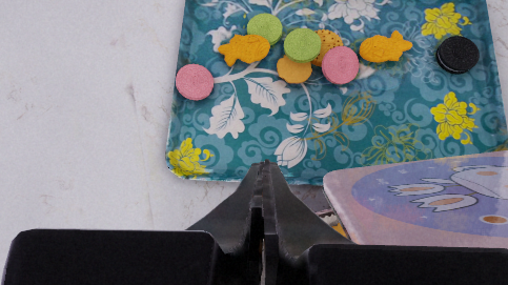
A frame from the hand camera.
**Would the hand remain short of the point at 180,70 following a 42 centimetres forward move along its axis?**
No.

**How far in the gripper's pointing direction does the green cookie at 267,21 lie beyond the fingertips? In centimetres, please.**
31.4

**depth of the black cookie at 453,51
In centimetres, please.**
42.6

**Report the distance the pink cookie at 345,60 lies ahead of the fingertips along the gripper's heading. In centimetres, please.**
25.5

